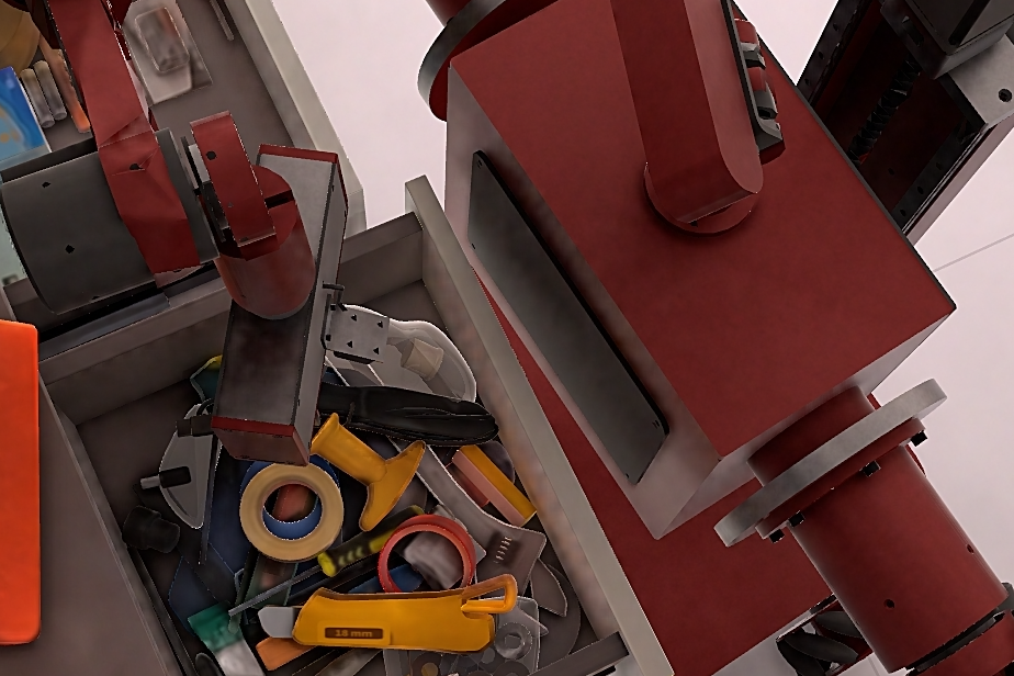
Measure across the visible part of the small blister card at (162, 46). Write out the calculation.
Real size ≈ 4.8 cm
Endpoints: (136, 58), (191, 35)
Apparent size = √((191 - 136)² + (58 - 35)²) = 60 px
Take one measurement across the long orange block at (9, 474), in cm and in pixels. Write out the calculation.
Real size ≈ 20.9 cm
Endpoints: (9, 321), (9, 645)
Apparent size = 645 - 321 = 324 px
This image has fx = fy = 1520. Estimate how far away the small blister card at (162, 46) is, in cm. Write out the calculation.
Distance from the camera = focal length · real size / apparent size = 1520 · 4.8 / 60 = 121.6 cm
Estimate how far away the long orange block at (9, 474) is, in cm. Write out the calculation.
Distance from the camera = focal length · real size / apparent size = 1520 · 20.9 / 324 = 98.0 cm
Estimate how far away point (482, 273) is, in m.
1.19
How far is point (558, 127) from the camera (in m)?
0.95
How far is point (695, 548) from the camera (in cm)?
168.0
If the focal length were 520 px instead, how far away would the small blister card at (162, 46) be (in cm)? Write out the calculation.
Distance from the camera = focal length · real size / apparent size = 520 · 4.8 / 60 = 41.6 cm
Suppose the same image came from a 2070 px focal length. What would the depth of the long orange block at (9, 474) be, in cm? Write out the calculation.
Distance from the camera = focal length · real size / apparent size = 2070 · 20.9 / 324 = 133.5 cm
